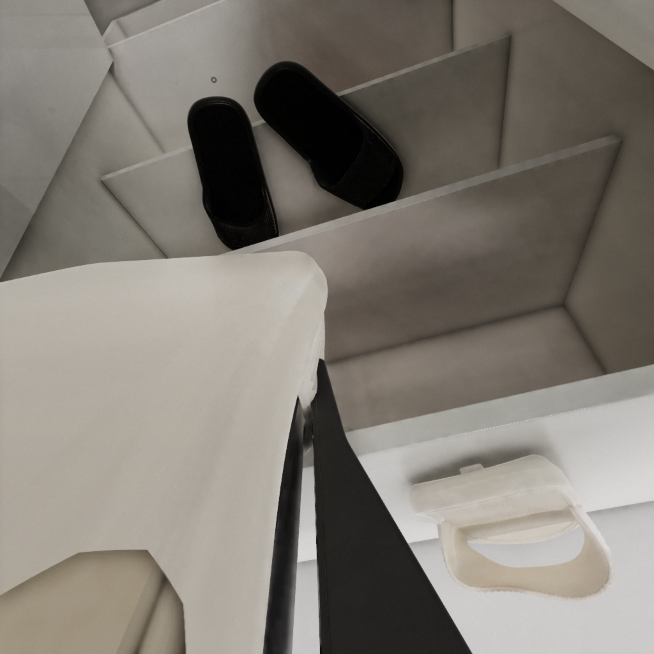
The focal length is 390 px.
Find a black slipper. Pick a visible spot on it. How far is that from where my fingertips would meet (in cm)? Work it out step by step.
Where the fingertips would meet: pixel (309, 375), depth ≈ 10.9 cm
Black slipper: pixel (238, 212), depth ≈ 61.8 cm
Forward = object depth - fingertip depth = 61.8 - 10.9 = 50.9 cm
Right of the fingertips ≈ -13.4 cm
Down from the fingertips ≈ -19.3 cm
Total distance = √(forward² + right² + down²) = √(50.9² + (-13.4)² + (-19.3)²) = 56.1 cm
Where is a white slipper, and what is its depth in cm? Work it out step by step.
Location: (538, 504)
Opposite edges: (450, 574), (578, 498)
Apparent span = √((578 - 450)² + (574 - 498)²) = 149 px
True span ≈ 9.8 cm
Distance = focal length · true span / apparent span = 390 · 9.8 / 149 = 25.7 cm
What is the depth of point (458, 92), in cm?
52.1
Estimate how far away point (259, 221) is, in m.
0.573
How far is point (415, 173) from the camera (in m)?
0.611
